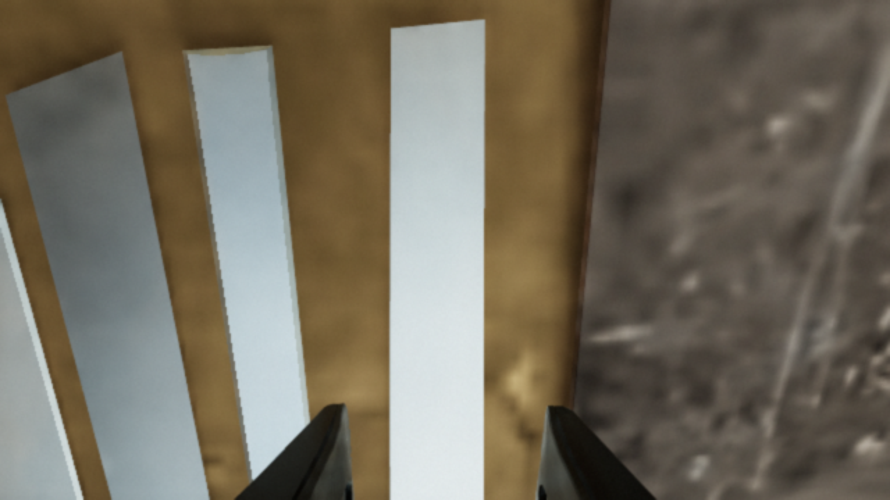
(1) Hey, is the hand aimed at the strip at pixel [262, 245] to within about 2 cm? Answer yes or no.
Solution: No
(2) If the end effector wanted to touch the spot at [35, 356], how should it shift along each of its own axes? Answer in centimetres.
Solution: 9.3 to the left / 1.1 down / 3.6 forward
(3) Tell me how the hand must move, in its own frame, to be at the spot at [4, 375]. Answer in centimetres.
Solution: 10.1 to the left / 1.6 down / 3.5 forward
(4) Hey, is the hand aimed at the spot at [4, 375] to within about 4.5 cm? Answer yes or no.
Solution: No
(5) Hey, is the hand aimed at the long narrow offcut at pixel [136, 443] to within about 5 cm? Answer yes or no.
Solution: No
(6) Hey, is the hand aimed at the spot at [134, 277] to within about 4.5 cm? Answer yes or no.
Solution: No
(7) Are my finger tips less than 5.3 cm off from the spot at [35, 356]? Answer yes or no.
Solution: No
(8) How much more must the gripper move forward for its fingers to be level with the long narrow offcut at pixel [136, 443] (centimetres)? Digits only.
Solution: 3.5
